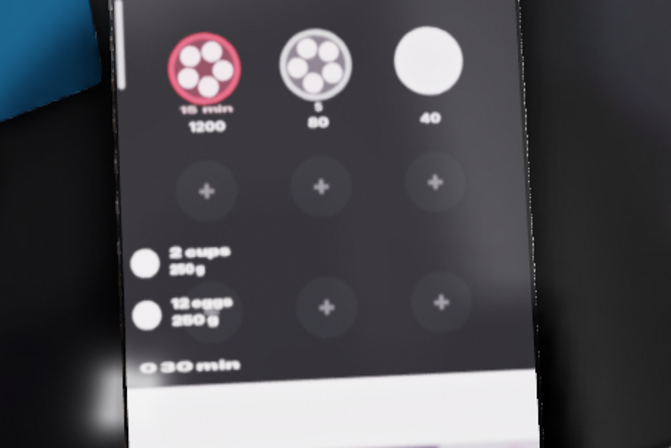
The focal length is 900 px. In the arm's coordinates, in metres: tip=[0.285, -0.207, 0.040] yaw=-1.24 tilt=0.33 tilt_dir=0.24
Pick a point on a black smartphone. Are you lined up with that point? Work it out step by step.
Black smartphone: at (277, 197)
Spot straight below the gripper: (318, 373)
Error right in the image: about -0.005 m
Error up in the image: about 0.030 m
Image right, in the arm's axes = (cos(yaw), sin(yaw)) = (cos(-1.24), sin(-1.24)) = (0.325, -0.946)
Image up, in the arm's axes = (-sin(yaw), cos(yaw)) = (0.946, 0.325)
Move = error right * image right + error up * image up = -0.005 * (0.325, -0.946) + 0.030 * (0.946, 0.325) = (0.027, 0.014) m
Target = tip + move = (0.285, -0.207) + (0.027, 0.014) = (0.312, -0.193) m
Distance to move = sqrt(0.027^2 + 0.014^2) = 0.030 m
Lined up (within 0.02 m)? 0.030 >= 0.02, so no
